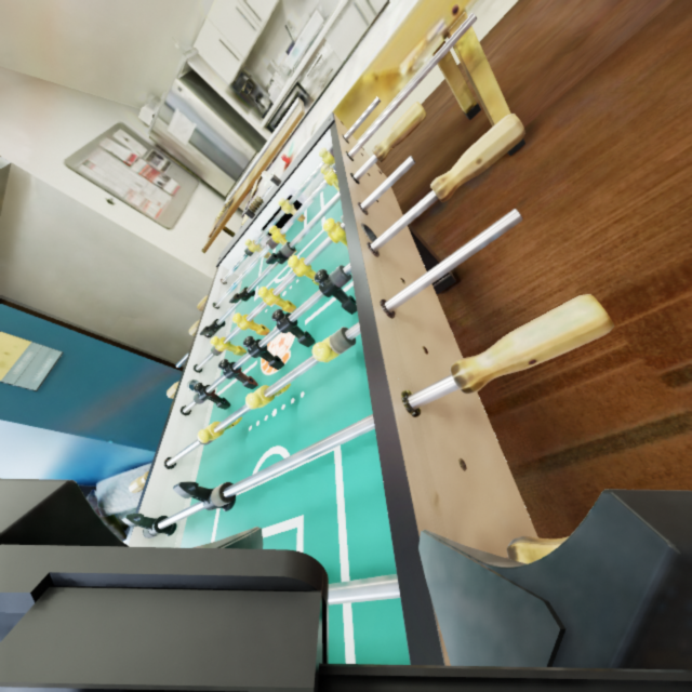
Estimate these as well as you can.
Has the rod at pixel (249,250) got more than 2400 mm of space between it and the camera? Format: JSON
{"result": false}
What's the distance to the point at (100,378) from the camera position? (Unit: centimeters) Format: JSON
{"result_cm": 161.9}
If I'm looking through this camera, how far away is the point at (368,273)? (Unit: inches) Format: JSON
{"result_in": 17.3}
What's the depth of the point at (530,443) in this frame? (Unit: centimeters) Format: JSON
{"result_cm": 93.8}
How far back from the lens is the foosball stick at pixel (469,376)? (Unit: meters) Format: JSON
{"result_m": 0.273}
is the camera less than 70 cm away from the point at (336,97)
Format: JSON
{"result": false}
